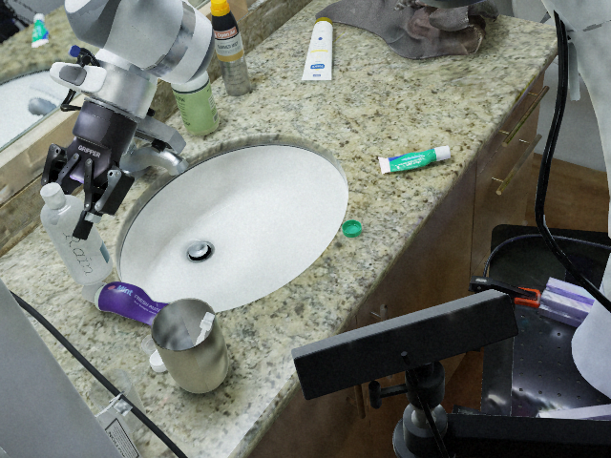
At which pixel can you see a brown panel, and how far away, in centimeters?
[520,214], 173.7 centimeters

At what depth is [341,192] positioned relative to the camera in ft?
4.05

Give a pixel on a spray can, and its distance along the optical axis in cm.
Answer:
(228, 60), 130.8 cm

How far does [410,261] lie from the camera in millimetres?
1200

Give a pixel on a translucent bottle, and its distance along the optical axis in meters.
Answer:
(83, 254), 0.939 meters

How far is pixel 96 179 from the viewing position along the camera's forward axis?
0.91 m

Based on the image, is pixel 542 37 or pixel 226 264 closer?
pixel 226 264

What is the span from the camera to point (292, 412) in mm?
1011

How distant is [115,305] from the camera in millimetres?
998

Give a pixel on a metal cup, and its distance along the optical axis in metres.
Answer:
(170, 330), 0.905 metres

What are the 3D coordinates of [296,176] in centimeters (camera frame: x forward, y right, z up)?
(132.1, -1.7, 10.0)

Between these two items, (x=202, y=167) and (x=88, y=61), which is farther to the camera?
(x=202, y=167)

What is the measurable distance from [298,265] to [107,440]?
0.71m

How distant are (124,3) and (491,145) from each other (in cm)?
80.7

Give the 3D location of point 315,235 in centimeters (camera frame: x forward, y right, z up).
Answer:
(125.6, 1.8, -1.1)

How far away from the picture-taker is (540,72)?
132.3cm

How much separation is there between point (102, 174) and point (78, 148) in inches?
2.23

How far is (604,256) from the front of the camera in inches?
44.59

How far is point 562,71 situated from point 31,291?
82.7 centimetres

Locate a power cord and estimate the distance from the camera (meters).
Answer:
[114, 426], 0.833 meters

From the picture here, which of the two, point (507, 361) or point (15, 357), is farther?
point (507, 361)

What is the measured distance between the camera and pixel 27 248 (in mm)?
1143
